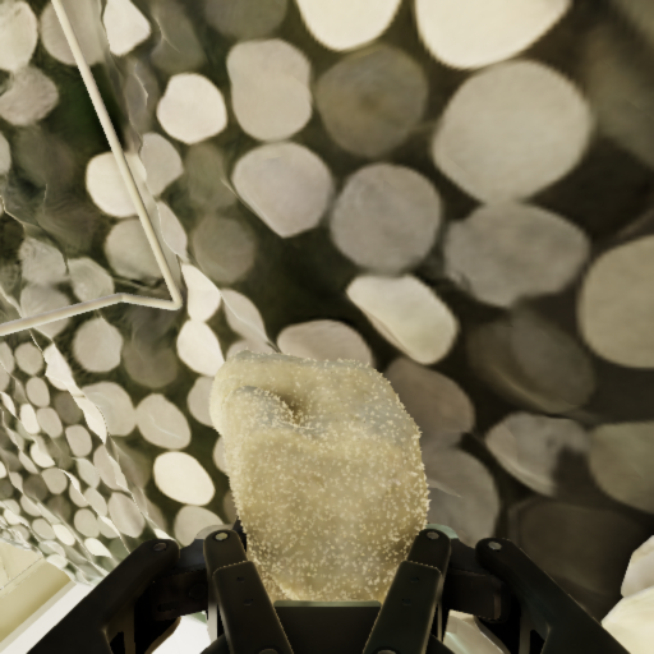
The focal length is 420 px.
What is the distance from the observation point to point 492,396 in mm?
201

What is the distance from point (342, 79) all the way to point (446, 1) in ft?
0.17

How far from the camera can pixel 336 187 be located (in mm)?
211

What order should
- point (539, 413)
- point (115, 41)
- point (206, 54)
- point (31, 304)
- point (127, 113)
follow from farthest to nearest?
point (31, 304)
point (127, 113)
point (115, 41)
point (206, 54)
point (539, 413)

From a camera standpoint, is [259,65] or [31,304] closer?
[259,65]

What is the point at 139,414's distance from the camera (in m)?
0.30

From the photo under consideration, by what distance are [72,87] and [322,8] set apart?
0.618ft

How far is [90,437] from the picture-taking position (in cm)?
34.8

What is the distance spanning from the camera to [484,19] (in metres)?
0.16

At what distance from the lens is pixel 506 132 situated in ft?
0.55

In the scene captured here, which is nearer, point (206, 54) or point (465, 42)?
point (465, 42)

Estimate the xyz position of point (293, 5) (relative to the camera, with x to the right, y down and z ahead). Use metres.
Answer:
(-0.016, -0.156, 0.203)

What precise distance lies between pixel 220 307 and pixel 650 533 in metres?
0.25

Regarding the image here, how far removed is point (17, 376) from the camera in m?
0.37

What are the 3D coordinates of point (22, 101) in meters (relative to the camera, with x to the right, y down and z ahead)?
(-0.205, -0.151, 0.281)

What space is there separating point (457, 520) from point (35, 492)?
1.387ft

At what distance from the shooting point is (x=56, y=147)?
277 millimetres
